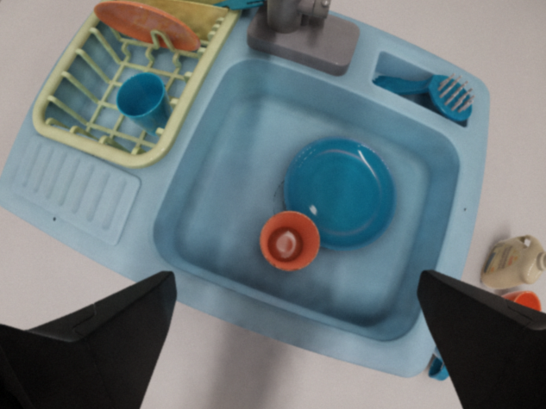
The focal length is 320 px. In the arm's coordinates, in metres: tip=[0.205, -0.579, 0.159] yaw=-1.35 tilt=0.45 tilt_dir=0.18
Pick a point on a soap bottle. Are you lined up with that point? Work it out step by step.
Soap bottle: pixel (517, 263)
Where the gripper would land: (279, 272)
Offset right in the picture ≈ 0.233 m
Offset up in the picture ≈ 0.001 m
Picture right, in the arm's axes = (cos(yaw), sin(yaw)) = (cos(-1.35), sin(-1.35)) = (0.219, -0.976)
Picture up, in the arm's axes = (-sin(yaw), cos(yaw)) = (0.976, 0.219)
Move = offset right · picture right + offset up · picture up = 0.233 · (0.219, -0.976) + 0.001 · (0.976, 0.219) = (0.052, -0.227) m
Target = tip + move = (0.205, -0.579) + (0.052, -0.227) = (0.257, -0.806) m
Distance to move = √(0.052² + (-0.227)²) = 0.233 m
Lined up (within 0.02 m)? 0.233 ≥ 0.02, so no
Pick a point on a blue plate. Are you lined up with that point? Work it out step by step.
Blue plate: pixel (354, 213)
Where the gripper would land: (279, 272)
Offset right in the picture ≈ 0.064 m
Offset up in the picture ≈ 0.049 m
Picture right, in the arm's axes = (cos(yaw), sin(yaw)) = (cos(-1.35), sin(-1.35)) = (0.219, -0.976)
Picture up, in the arm's axes = (-sin(yaw), cos(yaw)) = (0.976, 0.219)
Move = offset right · picture right + offset up · picture up = 0.064 · (0.219, -0.976) + 0.049 · (0.976, 0.219) = (0.062, -0.052) m
Target = tip + move = (0.205, -0.579) + (0.062, -0.052) = (0.267, -0.631) m
Distance to move = √(0.062² + (-0.052)²) = 0.081 m
Lined up (within 0.02 m)? 0.081 ≥ 0.02, so no
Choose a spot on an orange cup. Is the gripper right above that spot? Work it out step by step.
Orange cup: pixel (285, 238)
Where the gripper would land: (279, 272)
Offset right in the picture ≈ 0.005 m
Offset up in the picture ≈ 0.029 m
Picture right, in the arm's axes = (cos(yaw), sin(yaw)) = (cos(-1.35), sin(-1.35)) = (0.219, -0.976)
Picture up, in the arm's axes = (-sin(yaw), cos(yaw)) = (0.976, 0.219)
Move = offset right · picture right + offset up · picture up = 0.005 · (0.219, -0.976) + 0.029 · (0.976, 0.219) = (0.029, 0.001) m
Target = tip + move = (0.205, -0.579) + (0.029, 0.001) = (0.234, -0.578) m
Distance to move = √(0.029² + 0.001²) = 0.029 m
Lined up (within 0.02 m)? 0.029 ≥ 0.02, so no
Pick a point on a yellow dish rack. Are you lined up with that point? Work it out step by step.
Yellow dish rack: pixel (183, 3)
Where the gripper would land: (279, 272)
Offset right in the picture ≈ -0.083 m
Offset up in the picture ≈ 0.226 m
Picture right, in the arm's axes = (cos(yaw), sin(yaw)) = (cos(-1.35), sin(-1.35)) = (0.219, -0.976)
Picture up, in the arm's axes = (-sin(yaw), cos(yaw)) = (0.976, 0.219)
Move = offset right · picture right + offset up · picture up = -0.083 · (0.219, -0.976) + 0.226 · (0.976, 0.219) = (0.202, 0.131) m
Target = tip + move = (0.205, -0.579) + (0.202, 0.131) = (0.407, -0.448) m
Distance to move = √(0.202² + 0.131²) = 0.241 m
Lined up (within 0.02 m)? 0.241 ≥ 0.02, so no
